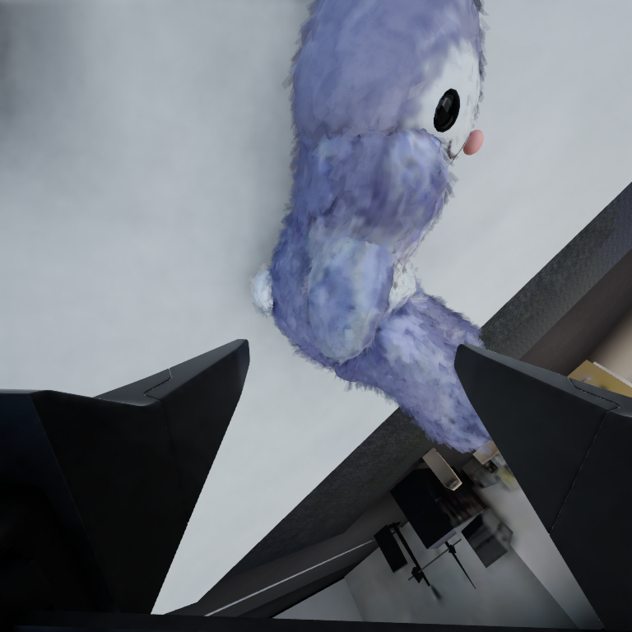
Tell me how far into the scene the purple rabbit doll @ column 344, row 296 sits, measured from the camera.
A) 5.1 inches
B) 7.9 inches
A
Which sits in front relative to the camera, the spot at column 184, row 374 or the spot at column 259, row 447?
A) the spot at column 184, row 374
B) the spot at column 259, row 447
A
How far is the purple rabbit doll @ column 344, row 296 located from the spot at column 272, row 448?
A) 13.9 inches
B) 6.3 inches
C) 30.4 inches
D) 66.8 inches
A
